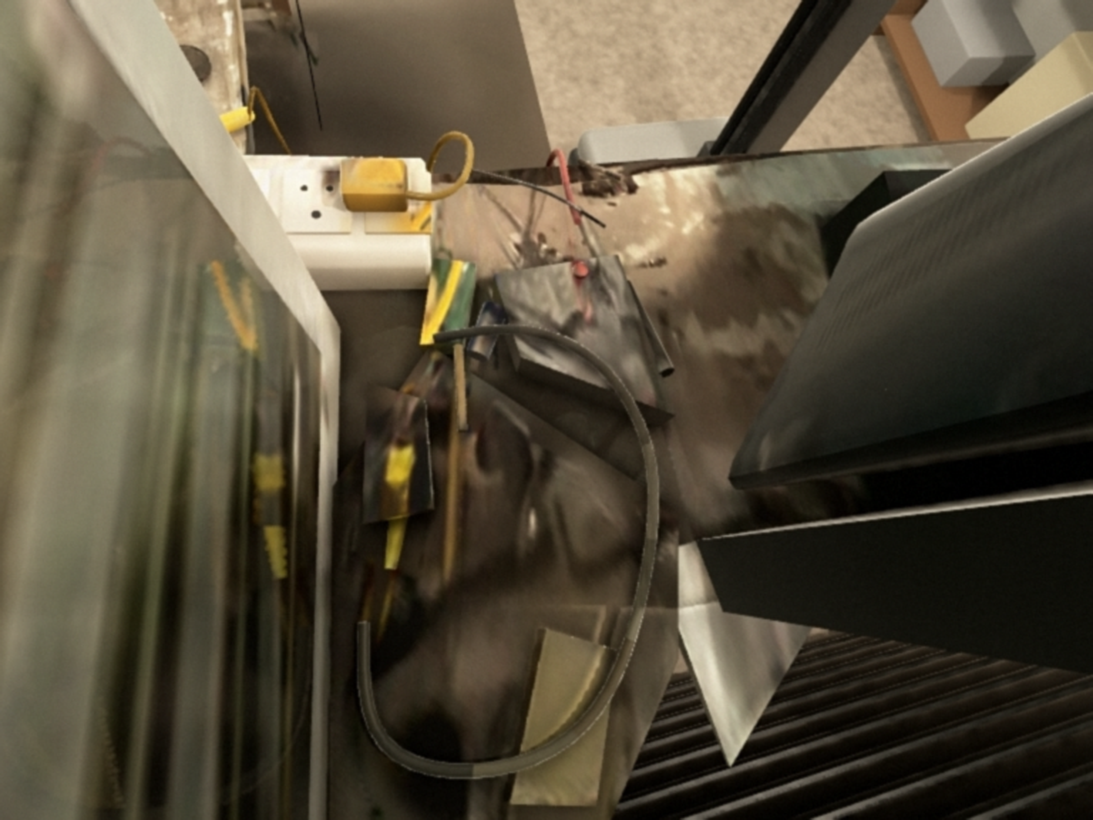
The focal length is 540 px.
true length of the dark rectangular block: 81mm
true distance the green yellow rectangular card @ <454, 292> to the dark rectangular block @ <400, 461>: 125mm
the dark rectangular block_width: 41mm
